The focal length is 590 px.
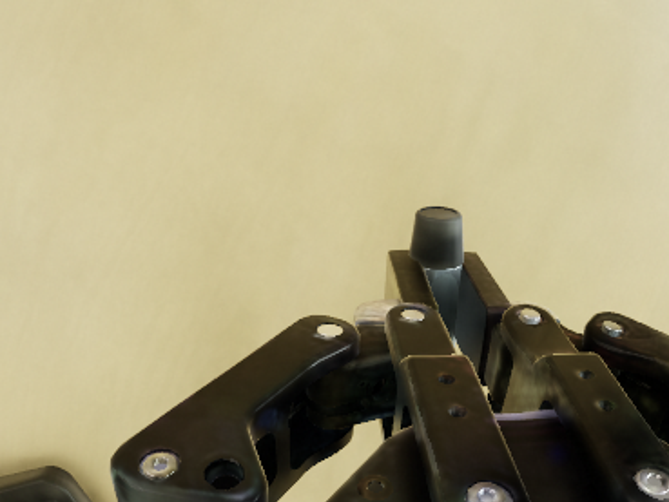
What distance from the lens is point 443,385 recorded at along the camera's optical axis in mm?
92

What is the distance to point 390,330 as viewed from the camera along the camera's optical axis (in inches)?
4.63

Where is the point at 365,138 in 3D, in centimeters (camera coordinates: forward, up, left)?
(20.8, 4.0, -1.1)

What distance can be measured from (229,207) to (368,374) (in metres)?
0.116

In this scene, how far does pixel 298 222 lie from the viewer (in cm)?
21.9

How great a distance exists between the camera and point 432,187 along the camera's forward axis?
0.216 m

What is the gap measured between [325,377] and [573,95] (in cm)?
15.3

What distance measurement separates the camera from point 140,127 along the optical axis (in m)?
0.203

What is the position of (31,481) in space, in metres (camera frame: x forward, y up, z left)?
(0.241, -0.109, 0.142)

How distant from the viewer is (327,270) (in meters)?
0.226

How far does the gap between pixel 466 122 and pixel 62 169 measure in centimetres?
15.1

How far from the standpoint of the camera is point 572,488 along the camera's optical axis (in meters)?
0.078

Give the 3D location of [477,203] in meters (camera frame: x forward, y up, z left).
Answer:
(0.219, 0.018, -0.054)

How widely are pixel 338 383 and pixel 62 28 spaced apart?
0.162 meters

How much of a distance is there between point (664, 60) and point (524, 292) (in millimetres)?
110

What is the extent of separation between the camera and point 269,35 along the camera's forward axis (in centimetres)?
19.3

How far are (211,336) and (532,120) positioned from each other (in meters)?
0.151

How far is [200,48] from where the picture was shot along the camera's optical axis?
0.635 ft
